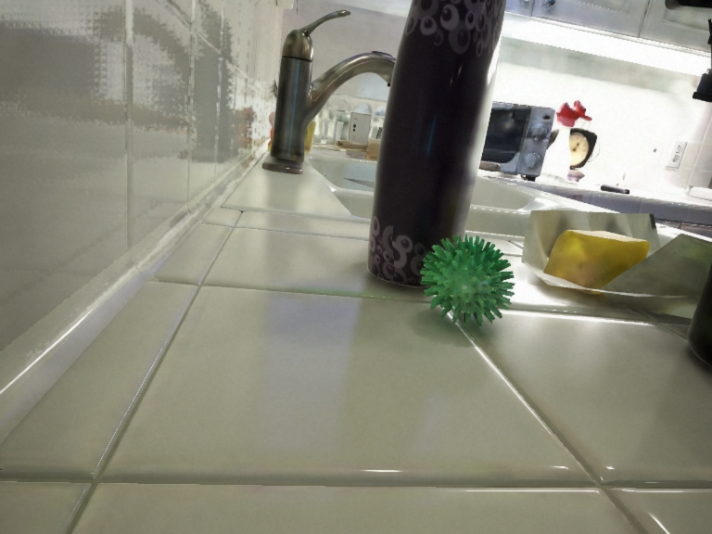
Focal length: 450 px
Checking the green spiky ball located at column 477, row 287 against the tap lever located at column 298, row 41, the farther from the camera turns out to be the tap lever.
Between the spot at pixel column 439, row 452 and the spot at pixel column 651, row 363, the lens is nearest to the spot at pixel column 439, row 452.
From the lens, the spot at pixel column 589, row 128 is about one thousand seven hundred eighty-two millimetres away.
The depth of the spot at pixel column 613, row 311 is two hundred thirty-seven millimetres.
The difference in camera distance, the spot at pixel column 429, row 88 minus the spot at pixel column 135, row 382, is seventy-one millimetres.
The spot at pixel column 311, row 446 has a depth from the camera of one hundred five millimetres.
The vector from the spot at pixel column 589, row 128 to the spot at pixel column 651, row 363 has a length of one thousand eight hundred eighty-seven millimetres.
